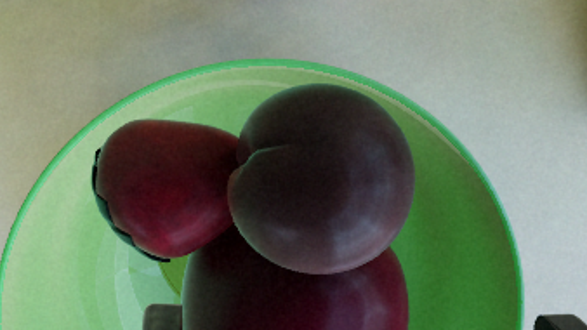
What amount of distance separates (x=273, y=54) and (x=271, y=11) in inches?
0.61

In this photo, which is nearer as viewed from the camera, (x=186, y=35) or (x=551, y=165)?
(x=186, y=35)

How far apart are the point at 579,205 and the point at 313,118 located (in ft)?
0.508

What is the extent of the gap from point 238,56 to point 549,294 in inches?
5.93

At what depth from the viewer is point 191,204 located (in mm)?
260

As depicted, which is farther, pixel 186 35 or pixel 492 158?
pixel 492 158

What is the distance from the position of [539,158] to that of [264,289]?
13.1 centimetres

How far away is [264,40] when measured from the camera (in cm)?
32.0

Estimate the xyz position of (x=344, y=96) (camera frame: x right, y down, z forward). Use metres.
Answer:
(0.013, -0.018, 0.241)

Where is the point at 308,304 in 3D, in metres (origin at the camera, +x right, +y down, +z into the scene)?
(0.004, 0.041, 0.263)

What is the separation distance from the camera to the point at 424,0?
1.061ft

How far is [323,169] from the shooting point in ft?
0.748

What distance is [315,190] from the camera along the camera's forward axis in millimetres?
228

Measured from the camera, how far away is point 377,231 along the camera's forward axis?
0.778 feet

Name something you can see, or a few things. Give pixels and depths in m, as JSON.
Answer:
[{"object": "red fruit", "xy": [172, 164], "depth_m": 0.259}, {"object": "dark plum", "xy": [316, 148], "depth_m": 0.229}]

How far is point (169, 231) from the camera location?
0.261 metres

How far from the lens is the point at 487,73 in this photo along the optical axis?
33.2 cm
